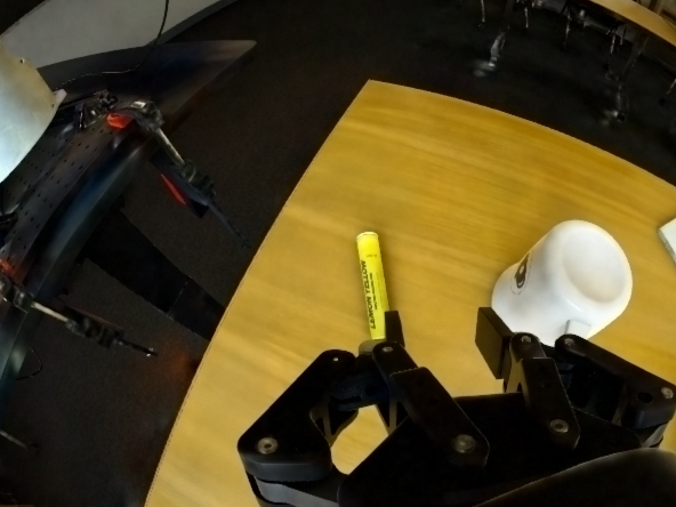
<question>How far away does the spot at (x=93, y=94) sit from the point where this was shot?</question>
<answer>30.7 cm</answer>
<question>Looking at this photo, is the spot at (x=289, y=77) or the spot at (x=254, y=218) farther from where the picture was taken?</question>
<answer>the spot at (x=289, y=77)</answer>
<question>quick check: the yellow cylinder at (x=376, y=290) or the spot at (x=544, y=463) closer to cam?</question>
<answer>the spot at (x=544, y=463)</answer>
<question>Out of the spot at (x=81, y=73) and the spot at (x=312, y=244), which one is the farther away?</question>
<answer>the spot at (x=81, y=73)</answer>
